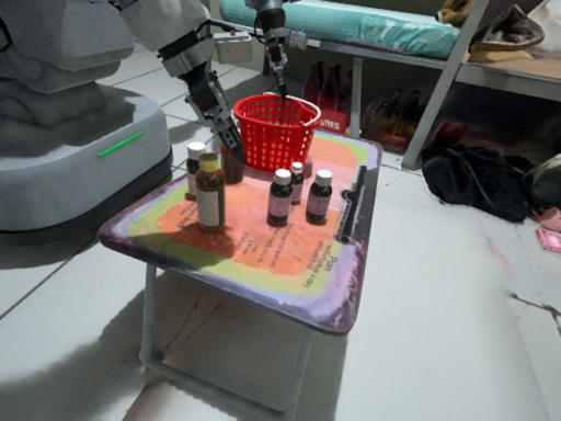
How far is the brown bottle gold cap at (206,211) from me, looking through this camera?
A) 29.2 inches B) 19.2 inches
B
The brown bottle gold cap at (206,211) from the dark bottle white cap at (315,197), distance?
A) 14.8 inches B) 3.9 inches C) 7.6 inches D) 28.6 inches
C
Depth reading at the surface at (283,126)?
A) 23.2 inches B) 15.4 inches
A
